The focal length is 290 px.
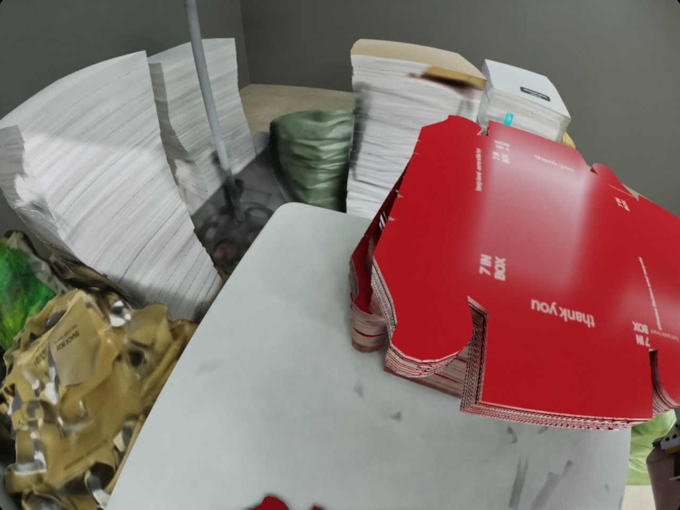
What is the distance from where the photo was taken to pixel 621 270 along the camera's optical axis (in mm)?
129

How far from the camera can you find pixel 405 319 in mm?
125

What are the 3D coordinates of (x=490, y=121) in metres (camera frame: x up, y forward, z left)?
(0.141, 0.257, -0.158)

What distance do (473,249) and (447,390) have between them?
0.613 feet

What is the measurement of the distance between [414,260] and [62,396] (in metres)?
0.531

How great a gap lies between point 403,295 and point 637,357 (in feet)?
0.472

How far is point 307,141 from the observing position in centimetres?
110.8

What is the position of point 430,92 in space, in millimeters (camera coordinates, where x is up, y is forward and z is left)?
(490, 757, -273)

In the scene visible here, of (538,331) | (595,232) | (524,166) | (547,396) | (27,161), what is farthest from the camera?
(27,161)

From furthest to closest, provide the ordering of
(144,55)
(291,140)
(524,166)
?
(291,140), (144,55), (524,166)

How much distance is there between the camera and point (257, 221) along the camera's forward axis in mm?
1315

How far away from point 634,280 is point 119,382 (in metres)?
0.601

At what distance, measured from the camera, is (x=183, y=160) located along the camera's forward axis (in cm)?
138.2

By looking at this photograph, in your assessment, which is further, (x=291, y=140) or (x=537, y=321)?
(x=291, y=140)

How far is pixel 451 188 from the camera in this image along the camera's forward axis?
7.20 inches

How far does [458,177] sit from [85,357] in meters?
0.609

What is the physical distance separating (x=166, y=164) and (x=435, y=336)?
788mm

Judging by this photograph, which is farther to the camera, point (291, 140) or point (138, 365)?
point (291, 140)

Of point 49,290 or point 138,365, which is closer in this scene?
point 138,365

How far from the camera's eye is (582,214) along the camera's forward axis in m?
0.163

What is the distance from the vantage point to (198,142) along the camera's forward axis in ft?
4.250

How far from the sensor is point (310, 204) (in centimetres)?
136.7

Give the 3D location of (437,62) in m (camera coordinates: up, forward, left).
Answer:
(0.578, 0.711, -0.293)
